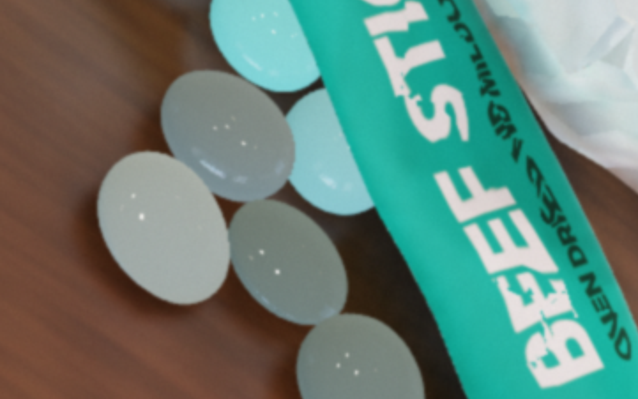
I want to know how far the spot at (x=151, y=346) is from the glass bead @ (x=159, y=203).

distance from the spot at (x=151, y=346) to the glass bead @ (x=159, y=203) is roughly 2cm

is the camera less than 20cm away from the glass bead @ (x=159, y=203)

No.

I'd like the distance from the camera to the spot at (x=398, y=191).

The camera is separated from the spot at (x=398, y=191) by 36cm.

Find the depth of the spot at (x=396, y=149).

In this image, the depth of the spot at (x=396, y=149) is roughly 37cm.

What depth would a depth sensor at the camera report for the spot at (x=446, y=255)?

The camera sees the spot at (x=446, y=255) at a depth of 36cm.

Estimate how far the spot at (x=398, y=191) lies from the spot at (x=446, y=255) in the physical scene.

Taking depth into account, the spot at (x=446, y=255) and the spot at (x=398, y=191) are 1cm apart.

